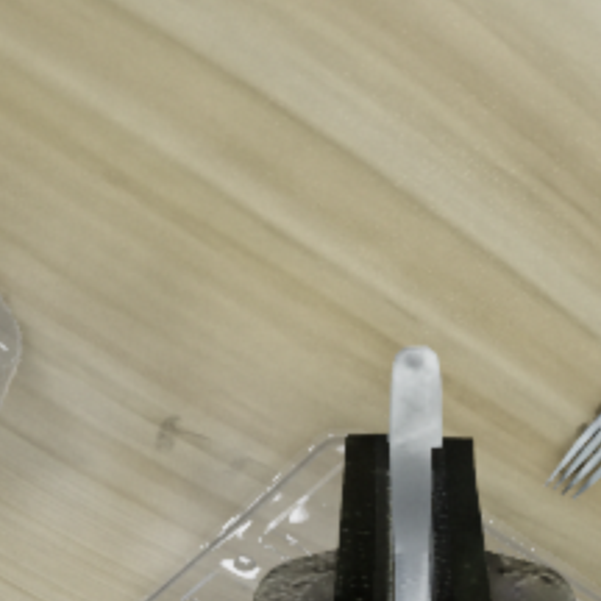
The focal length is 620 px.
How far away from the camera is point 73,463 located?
0.884 feet

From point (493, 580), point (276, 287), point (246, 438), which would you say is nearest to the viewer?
point (493, 580)

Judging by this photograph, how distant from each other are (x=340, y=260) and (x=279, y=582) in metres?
0.141

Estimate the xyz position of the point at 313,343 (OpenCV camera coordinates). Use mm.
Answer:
(5, 16, 225)

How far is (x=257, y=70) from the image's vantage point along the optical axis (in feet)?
0.602

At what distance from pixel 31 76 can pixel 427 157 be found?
0.137 m

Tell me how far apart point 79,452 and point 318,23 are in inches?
8.10

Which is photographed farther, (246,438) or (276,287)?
(246,438)

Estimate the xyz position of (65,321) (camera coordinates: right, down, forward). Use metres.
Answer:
(-0.094, 0.007, 0.234)

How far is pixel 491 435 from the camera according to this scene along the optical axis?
234 millimetres

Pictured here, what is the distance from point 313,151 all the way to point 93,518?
0.693ft

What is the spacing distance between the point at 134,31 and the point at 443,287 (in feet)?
0.443

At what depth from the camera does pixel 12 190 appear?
212mm

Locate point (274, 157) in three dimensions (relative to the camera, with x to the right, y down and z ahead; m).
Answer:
(-0.009, -0.046, 0.195)

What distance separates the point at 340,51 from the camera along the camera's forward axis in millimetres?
178

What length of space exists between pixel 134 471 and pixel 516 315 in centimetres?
17.8

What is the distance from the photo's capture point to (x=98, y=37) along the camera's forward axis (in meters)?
0.184

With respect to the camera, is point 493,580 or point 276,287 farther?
point 276,287

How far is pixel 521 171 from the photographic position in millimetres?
186

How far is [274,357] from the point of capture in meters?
0.229

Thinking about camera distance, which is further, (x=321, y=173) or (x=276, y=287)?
(x=276, y=287)

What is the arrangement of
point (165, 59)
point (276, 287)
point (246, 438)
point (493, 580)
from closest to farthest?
point (493, 580)
point (165, 59)
point (276, 287)
point (246, 438)

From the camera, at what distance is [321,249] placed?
0.208 m
